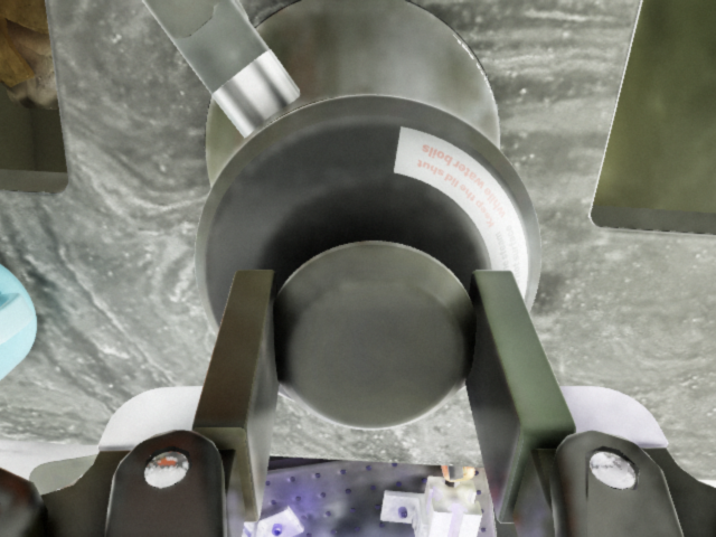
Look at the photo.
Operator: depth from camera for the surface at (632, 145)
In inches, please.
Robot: 27.4 in
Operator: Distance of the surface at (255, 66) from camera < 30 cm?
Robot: Yes
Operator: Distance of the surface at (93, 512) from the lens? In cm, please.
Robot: 6.1 cm
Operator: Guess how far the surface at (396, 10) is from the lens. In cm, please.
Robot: 23.1 cm
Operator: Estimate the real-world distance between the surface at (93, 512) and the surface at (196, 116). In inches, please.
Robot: 10.3 in
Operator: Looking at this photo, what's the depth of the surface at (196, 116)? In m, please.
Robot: 0.292 m
